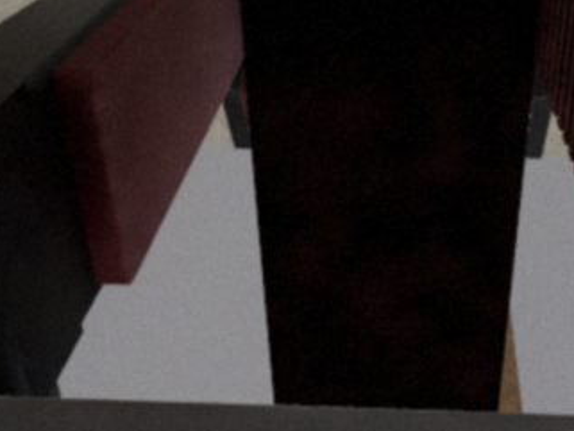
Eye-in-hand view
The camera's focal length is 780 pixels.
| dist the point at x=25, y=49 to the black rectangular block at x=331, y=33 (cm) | 6 |
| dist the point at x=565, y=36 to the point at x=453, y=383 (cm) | 8 |
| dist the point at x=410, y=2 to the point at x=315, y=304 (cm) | 6 |
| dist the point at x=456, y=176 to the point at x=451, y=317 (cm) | 3 |
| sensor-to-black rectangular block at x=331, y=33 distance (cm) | 12 |
